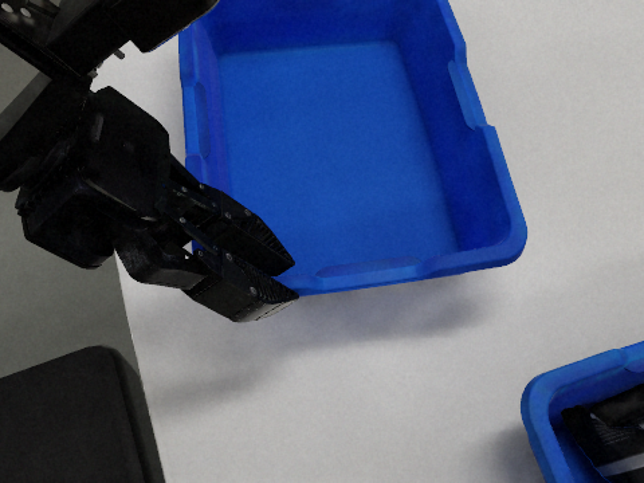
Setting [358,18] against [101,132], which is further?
[358,18]

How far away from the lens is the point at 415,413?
43.1cm

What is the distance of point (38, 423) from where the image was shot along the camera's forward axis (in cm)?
90.6

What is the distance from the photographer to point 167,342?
44.7 centimetres

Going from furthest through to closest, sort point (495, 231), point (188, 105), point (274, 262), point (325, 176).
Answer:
1. point (325, 176)
2. point (188, 105)
3. point (495, 231)
4. point (274, 262)

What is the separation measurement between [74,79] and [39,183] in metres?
0.053

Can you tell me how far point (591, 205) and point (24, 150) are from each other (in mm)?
457

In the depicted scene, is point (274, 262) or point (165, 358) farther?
point (165, 358)

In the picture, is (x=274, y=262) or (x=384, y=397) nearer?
(x=274, y=262)

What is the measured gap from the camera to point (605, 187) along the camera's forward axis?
532 mm

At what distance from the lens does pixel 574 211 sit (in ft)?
1.703

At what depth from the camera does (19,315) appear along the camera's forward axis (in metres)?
1.251

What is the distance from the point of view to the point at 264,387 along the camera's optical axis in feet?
1.428

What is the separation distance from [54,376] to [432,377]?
726 millimetres

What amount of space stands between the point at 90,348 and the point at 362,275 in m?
0.724

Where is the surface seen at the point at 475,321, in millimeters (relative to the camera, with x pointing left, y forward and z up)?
(-123, 467, -64)

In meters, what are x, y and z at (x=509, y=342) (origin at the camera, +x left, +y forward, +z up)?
(-0.148, 0.460, -0.080)

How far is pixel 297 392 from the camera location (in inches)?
17.10

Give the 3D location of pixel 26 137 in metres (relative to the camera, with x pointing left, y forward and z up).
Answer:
(0.132, 0.260, 0.047)

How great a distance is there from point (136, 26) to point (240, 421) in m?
0.291

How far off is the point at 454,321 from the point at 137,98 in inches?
14.09

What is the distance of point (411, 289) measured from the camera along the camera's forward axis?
47.7 centimetres

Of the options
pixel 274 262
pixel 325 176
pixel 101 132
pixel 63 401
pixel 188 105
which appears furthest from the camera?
pixel 63 401
